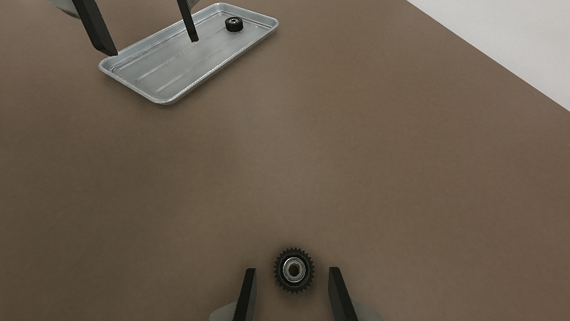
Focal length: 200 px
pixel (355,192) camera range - 18 centimetres
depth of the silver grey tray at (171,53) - 31 centimetres
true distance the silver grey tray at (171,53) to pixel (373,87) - 30 centimetres
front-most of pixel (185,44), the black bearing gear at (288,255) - The black bearing gear at (288,255)
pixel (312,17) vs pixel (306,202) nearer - Pixel (306,202)
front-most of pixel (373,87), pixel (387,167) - Pixel (387,167)
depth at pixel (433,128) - 22 centimetres
